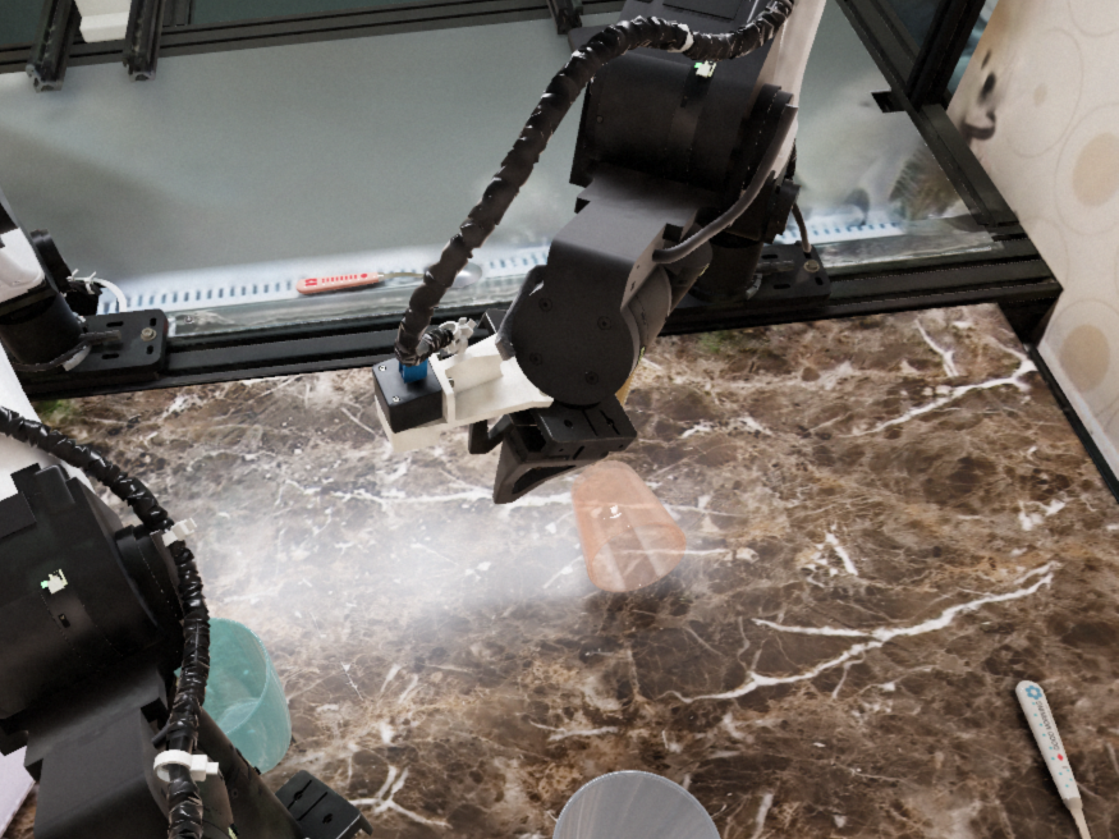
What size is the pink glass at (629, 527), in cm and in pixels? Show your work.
Real size ≈ 9.8 cm
Edge pixels: (612, 460), (644, 586)
Size in the image = √((644 - 612)² + (586 - 460)²) = 130 px
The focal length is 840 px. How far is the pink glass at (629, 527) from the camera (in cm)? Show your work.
Distance from the camera = focal length × real size / size in the image = 840 × 9.8 / 130 = 63.3 cm
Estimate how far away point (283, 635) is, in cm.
62.9
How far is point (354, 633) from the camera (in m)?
0.627
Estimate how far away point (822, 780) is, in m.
0.559
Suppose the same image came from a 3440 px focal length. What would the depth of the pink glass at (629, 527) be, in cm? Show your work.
Distance from the camera = focal length × real size / size in the image = 3440 × 9.8 / 130 = 259.3 cm
